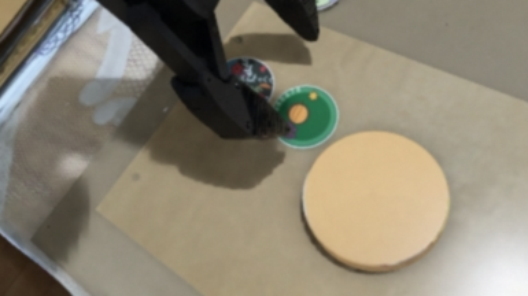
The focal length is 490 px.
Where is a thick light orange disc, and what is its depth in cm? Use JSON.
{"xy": [358, 207], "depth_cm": 31.9}
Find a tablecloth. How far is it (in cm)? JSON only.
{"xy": [100, 99], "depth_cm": 45.8}
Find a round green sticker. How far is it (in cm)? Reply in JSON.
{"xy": [321, 117], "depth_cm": 37.3}
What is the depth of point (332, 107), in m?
0.373
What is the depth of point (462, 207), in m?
0.316
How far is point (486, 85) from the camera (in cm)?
35.0
